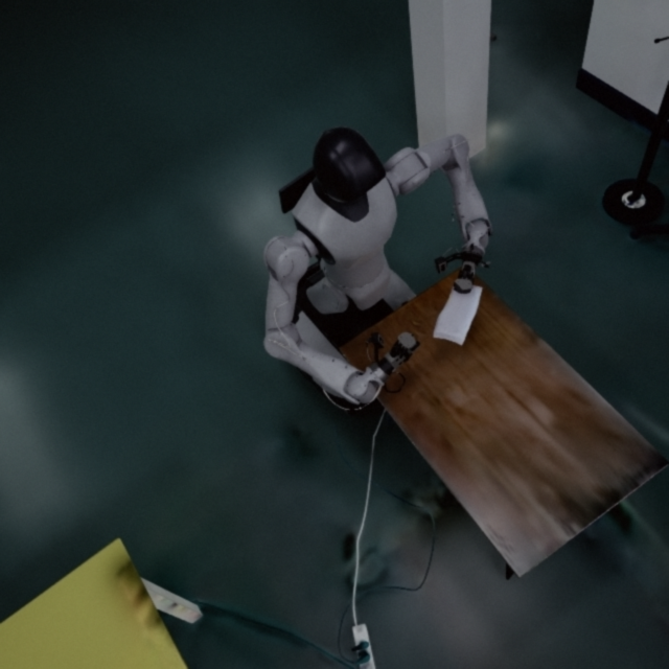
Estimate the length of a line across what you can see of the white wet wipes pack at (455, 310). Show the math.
Actual size ≈ 10.6 cm
Edge pixels: (444, 306), (472, 318)
Size in the image = sqrt((472 - 444)^2 + (318 - 306)^2) = 30 px
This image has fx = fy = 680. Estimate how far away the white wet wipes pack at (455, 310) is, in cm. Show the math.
Depth = focal length * actual size / size in the image = 680 * 10.6 / 30 = 240.3 cm
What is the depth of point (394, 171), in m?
2.173
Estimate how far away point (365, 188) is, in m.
1.839
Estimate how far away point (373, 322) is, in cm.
308.3
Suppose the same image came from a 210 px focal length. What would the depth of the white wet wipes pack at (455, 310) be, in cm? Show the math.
Depth = focal length * actual size / size in the image = 210 * 10.6 / 30 = 74.2 cm
